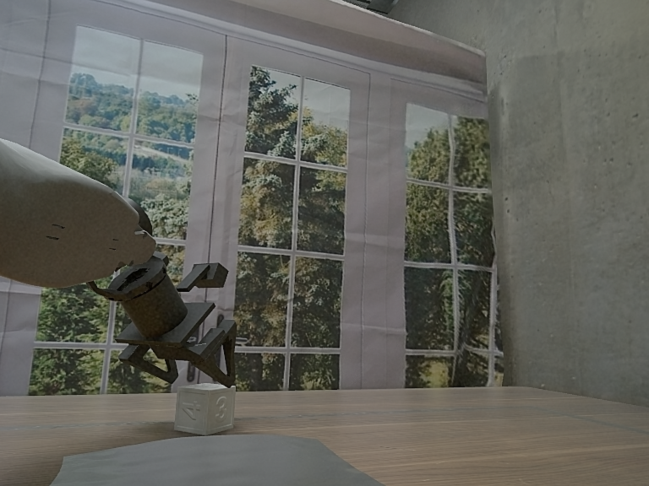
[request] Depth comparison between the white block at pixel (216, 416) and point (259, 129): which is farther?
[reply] Point (259, 129)
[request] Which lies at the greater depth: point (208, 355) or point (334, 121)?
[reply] Point (334, 121)
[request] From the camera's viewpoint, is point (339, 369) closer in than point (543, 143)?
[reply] Yes
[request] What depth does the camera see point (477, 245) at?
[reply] 1127 millimetres
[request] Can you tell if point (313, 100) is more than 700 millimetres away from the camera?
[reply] Yes
